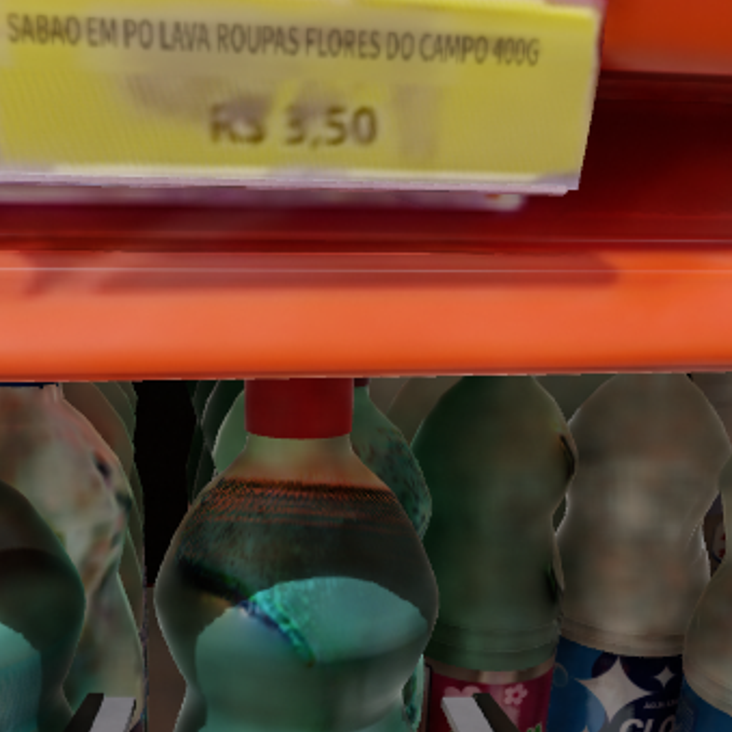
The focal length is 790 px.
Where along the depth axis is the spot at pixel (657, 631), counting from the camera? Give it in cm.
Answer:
36.5 cm
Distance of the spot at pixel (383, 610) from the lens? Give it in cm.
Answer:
17.5 cm
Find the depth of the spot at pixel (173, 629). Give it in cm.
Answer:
17.7 cm
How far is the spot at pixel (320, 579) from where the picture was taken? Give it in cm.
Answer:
17.1 cm
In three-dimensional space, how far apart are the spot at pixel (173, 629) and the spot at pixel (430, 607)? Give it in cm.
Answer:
6.3 cm
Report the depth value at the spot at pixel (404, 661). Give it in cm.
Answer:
18.2 cm
